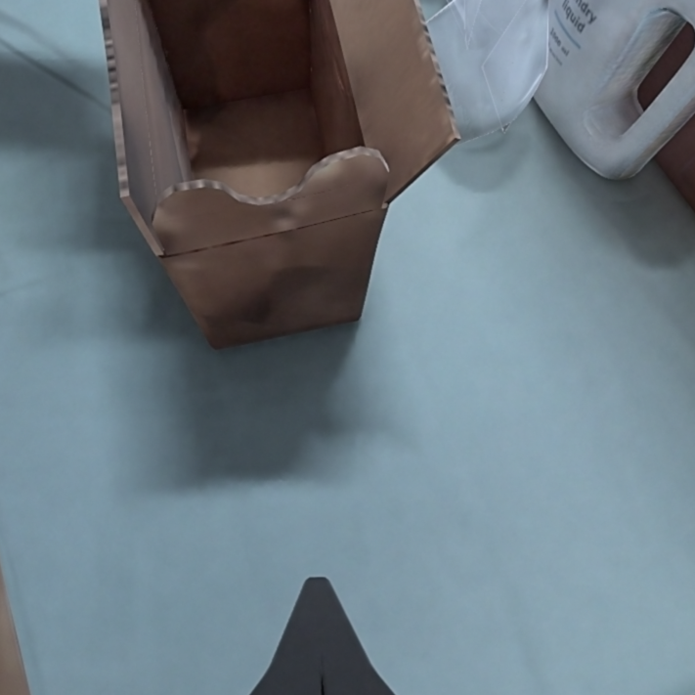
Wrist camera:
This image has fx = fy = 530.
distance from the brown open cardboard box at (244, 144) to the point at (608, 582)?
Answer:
About 41.2 cm
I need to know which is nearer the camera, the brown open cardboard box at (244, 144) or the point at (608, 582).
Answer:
The point at (608, 582)
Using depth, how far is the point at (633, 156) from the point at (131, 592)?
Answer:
About 47.2 cm
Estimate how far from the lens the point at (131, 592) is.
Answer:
About 33.2 cm
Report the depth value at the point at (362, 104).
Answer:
About 27.8 cm
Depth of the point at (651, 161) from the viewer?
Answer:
About 45.1 cm
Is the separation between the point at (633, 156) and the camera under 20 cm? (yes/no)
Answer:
No
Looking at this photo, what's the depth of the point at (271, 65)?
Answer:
About 41.9 cm
